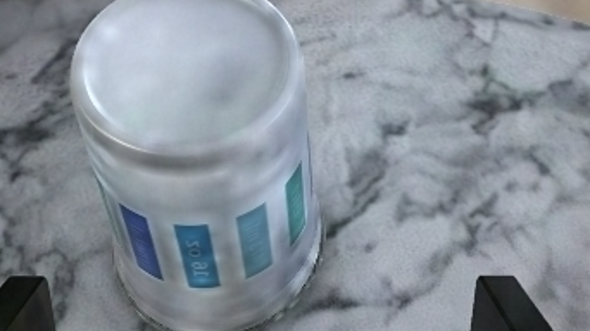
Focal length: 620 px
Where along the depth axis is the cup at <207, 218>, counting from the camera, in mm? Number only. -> 184
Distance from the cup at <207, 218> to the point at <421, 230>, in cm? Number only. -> 13.4
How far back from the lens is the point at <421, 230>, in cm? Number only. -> 28.7
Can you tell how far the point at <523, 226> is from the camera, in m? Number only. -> 0.289
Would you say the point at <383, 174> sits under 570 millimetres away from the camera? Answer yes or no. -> yes
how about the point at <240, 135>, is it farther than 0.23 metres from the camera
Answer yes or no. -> no
